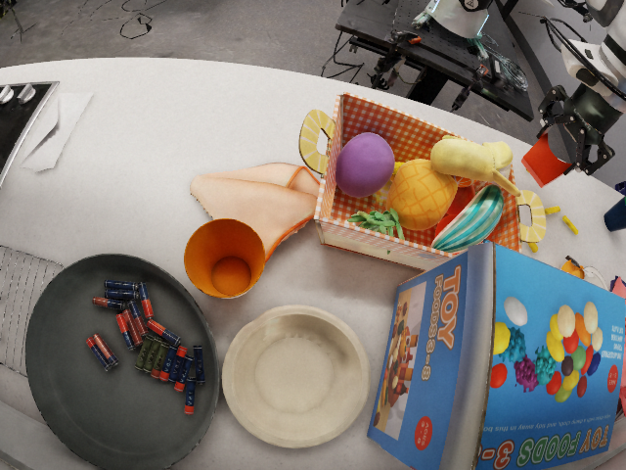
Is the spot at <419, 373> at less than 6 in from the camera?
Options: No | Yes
No
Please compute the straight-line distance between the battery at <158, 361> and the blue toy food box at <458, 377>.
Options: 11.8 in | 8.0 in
11.8 in
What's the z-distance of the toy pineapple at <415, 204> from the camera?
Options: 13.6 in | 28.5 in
13.6 in
